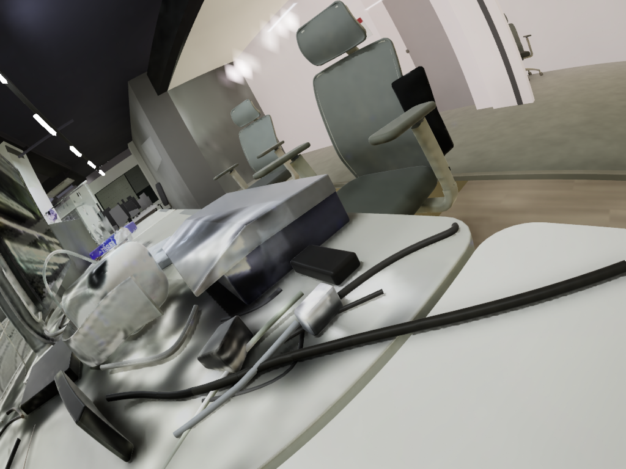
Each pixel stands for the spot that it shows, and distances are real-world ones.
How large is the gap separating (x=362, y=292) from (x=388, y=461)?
0.358ft

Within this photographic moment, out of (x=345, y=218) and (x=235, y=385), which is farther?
(x=345, y=218)

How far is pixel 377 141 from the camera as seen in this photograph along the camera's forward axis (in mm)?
728

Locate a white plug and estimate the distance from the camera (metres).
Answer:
(312,317), 0.164 metres

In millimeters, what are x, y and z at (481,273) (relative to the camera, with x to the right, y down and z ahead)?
(90, 21, 145)

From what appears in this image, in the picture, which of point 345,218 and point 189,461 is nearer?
point 189,461

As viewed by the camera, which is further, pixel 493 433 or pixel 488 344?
pixel 488 344

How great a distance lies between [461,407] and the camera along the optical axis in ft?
0.300

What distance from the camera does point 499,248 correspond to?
0.499 feet

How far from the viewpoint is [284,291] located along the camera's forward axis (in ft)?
0.761

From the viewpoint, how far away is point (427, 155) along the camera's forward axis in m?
0.883

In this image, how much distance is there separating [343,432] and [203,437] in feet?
0.263

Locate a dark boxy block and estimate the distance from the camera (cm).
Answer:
(230, 333), 17.4 cm

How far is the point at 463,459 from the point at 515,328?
2.35 inches

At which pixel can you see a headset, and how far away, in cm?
(133, 292), 22.8 cm

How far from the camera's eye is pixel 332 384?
0.132m

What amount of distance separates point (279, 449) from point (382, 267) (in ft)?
0.413

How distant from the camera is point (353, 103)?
1222 millimetres

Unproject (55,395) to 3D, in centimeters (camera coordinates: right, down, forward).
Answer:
(-32.5, 20.4, 25.0)

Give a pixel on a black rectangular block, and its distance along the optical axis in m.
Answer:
[318,261], 0.218 m

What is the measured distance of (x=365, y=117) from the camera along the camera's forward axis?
121.0 centimetres

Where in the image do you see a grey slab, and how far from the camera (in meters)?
[238, 225], 0.235 meters
